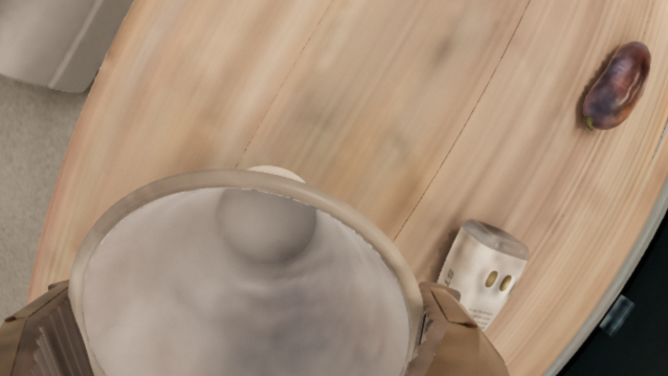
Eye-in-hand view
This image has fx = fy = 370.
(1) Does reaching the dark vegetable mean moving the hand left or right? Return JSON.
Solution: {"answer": "right"}
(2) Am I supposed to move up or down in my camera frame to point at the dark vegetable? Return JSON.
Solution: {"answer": "up"}
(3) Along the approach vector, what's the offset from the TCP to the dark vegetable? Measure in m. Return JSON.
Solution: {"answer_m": 0.145}
